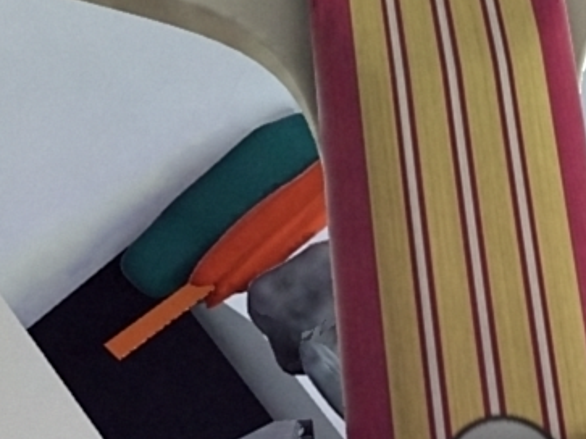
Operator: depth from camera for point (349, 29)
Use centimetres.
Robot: It's about 10.7 cm away.
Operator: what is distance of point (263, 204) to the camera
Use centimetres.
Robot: Estimated at 156.9 cm.
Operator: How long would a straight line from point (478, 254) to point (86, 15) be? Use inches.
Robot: 46.1 in or so.
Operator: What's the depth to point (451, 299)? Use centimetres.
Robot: Estimated at 9.5 cm.
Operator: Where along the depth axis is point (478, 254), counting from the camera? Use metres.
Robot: Roughly 0.097 m from the viewpoint.
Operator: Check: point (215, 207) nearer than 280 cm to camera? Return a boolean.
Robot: True
